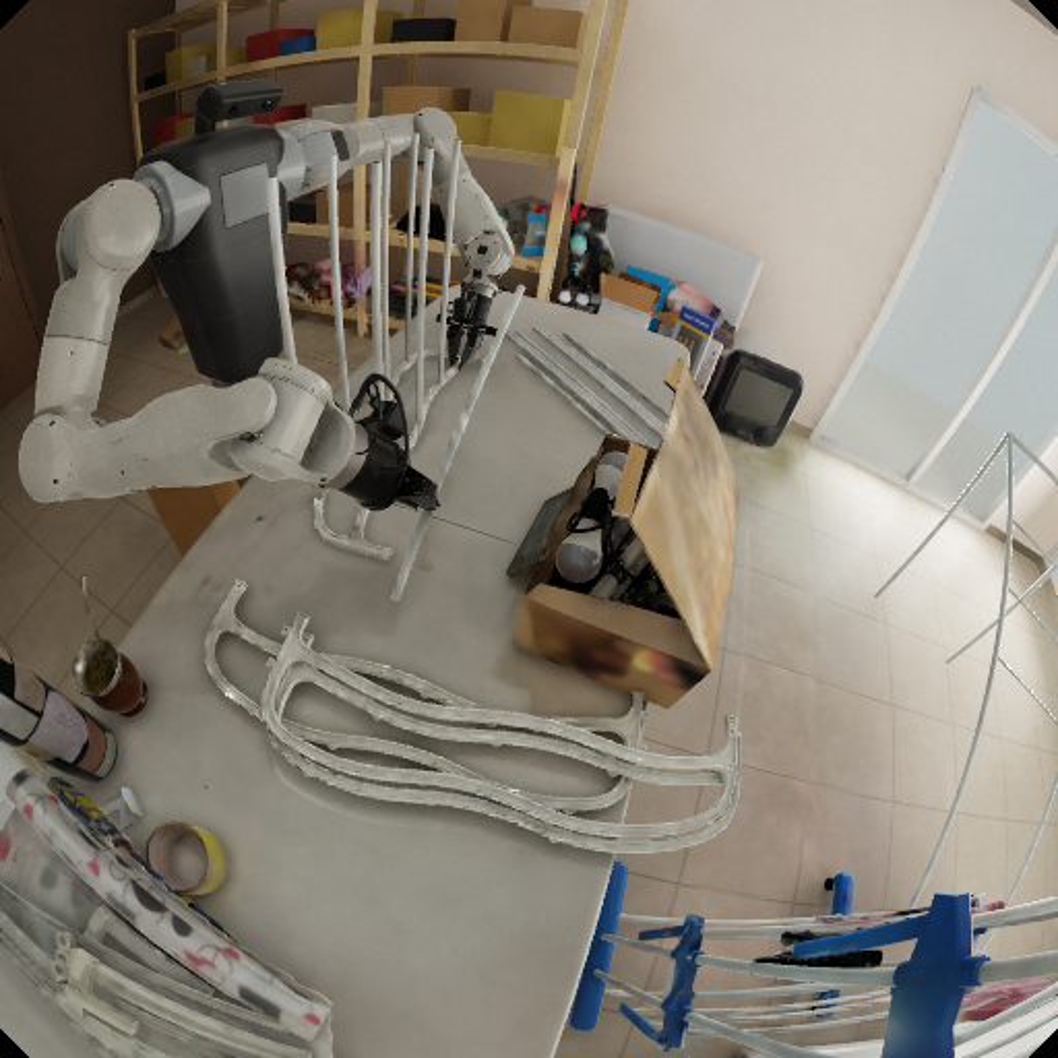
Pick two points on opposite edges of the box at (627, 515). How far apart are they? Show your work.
Actual size ≈ 23.3 cm
Edges: (569, 493), (733, 556)
Size in the image = √((733 - 569)² + (556 - 493)²) = 176 px
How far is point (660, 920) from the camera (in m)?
0.893
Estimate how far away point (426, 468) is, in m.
0.847
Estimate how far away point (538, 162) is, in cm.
154.2
